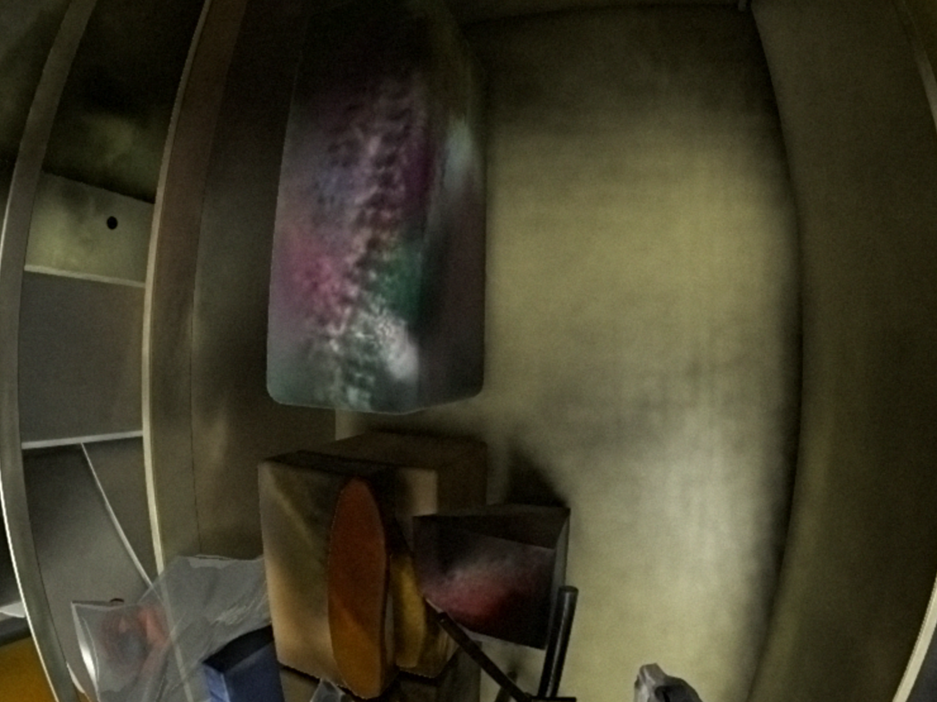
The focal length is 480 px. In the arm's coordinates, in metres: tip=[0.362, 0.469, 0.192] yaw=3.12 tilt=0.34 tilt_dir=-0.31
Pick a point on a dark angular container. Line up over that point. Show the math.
Dark angular container: pixel (508, 596)
Where the gripper would land: (576, 499)
Error right in the picture ≈ -0.019 m
Error up in the picture ≈ -0.020 m
Picture right, in the arm's axes = (cos(yaw), sin(yaw)) = (cos(3.12), sin(3.12)) = (-1.000, 0.022)
Picture up, in the arm's axes = (-sin(yaw), cos(yaw)) = (-0.022, -1.000)
Move = error right × picture right + error up × picture up = -0.019 × (-1.000, 0.022) + (-0.020) × (-0.022, -1.000) = (0.019, 0.020) m
New position = tip + move = (0.362, 0.469) + (0.019, 0.020) = (0.381, 0.489) m
Length of the move = √(0.019² + 0.020²) = 0.028 m
Already lined up (within 0.02 m)? 0.028 ≥ 0.02, so no
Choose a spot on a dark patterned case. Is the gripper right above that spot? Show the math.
Dark patterned case: pixel (347, 182)
Where the gripper would land: (576, 499)
Error right in the picture ≈ -0.091 m
Error up in the picture ≈ 0.168 m
Picture right, in the arm's axes = (cos(yaw), sin(yaw)) = (cos(3.12), sin(3.12)) = (-1.000, 0.022)
Picture up, in the arm's axes = (-sin(yaw), cos(yaw)) = (-0.022, -1.000)
Move = error right × picture right + error up × picture up = -0.091 × (-1.000, 0.022) + 0.168 × (-0.022, -1.000) = (0.087, -0.170) m
New position = tip + move = (0.362, 0.469) + (0.087, -0.170) = (0.449, 0.299) m
Length of the move = √(0.087² + (-0.170)²) = 0.191 m
Lined up (within 0.02 m)? 0.191 ≥ 0.02, so no
